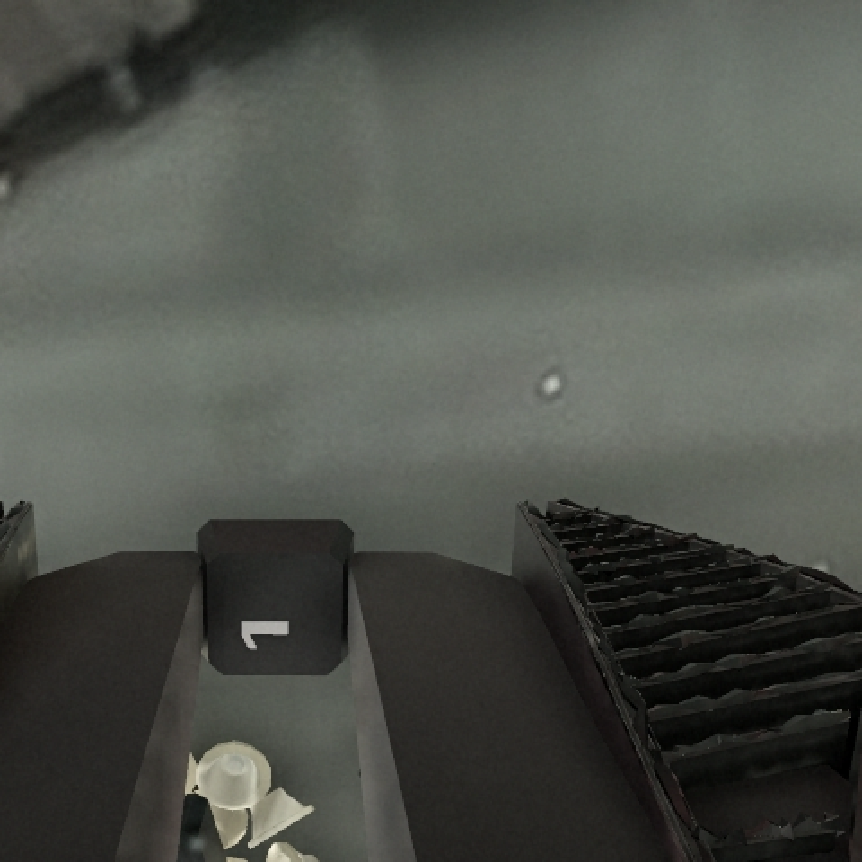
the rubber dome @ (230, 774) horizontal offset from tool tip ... left 0.7 cm
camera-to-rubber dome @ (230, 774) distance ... 15.8 cm
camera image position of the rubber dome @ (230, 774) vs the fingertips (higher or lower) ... lower
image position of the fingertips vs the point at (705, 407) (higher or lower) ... lower
